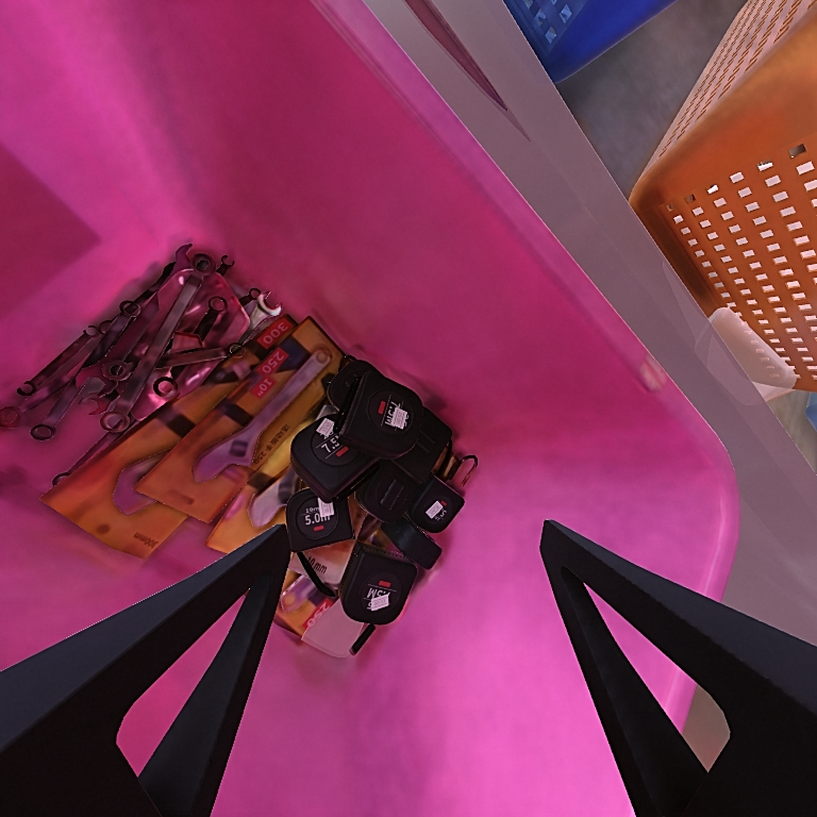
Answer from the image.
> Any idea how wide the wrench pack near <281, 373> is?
0.084 meters.
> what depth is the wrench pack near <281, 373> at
0.365 meters.
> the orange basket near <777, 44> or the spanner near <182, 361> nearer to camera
The orange basket.
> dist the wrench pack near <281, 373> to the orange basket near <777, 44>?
0.405 meters.
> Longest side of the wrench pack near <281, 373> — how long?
0.256 meters.
